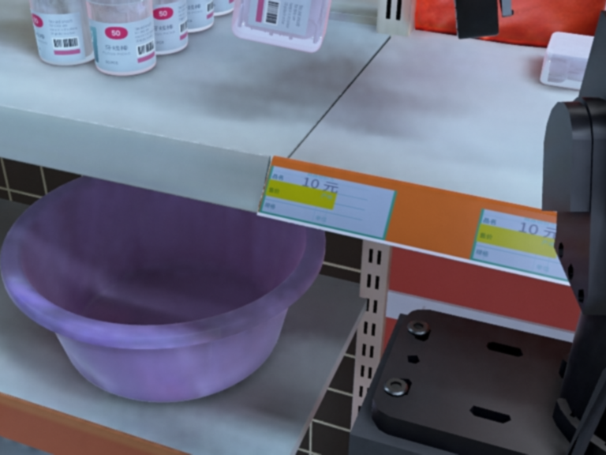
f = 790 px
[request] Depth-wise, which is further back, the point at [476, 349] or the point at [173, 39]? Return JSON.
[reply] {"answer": "point at [173, 39]"}
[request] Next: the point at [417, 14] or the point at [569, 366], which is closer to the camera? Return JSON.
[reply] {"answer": "point at [569, 366]"}
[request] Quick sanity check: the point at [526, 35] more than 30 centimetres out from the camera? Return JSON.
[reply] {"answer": true}
